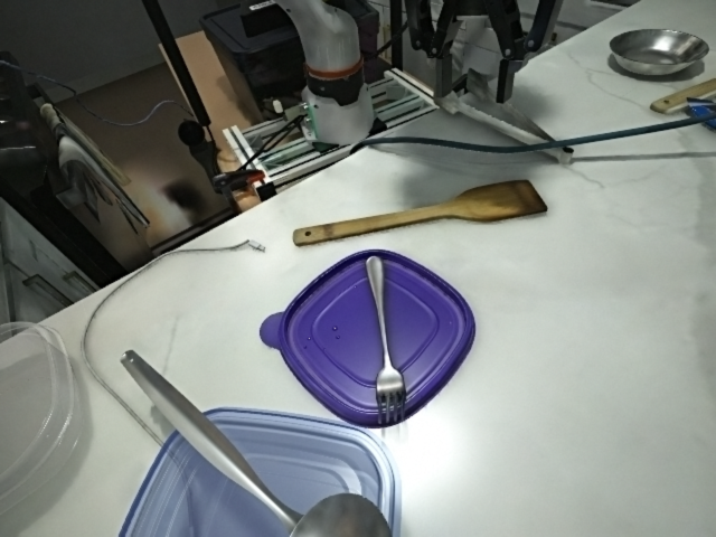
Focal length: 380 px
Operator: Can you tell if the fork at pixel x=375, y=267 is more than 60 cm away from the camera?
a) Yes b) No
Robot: b
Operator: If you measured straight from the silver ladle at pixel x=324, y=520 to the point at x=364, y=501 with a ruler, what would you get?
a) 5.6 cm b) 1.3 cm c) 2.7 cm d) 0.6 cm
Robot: c
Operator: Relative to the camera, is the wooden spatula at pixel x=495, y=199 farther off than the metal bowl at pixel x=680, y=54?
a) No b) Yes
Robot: a
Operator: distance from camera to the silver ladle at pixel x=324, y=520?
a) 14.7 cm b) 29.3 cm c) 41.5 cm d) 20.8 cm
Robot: d
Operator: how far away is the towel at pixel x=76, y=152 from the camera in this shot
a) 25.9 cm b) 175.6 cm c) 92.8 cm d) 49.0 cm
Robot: c
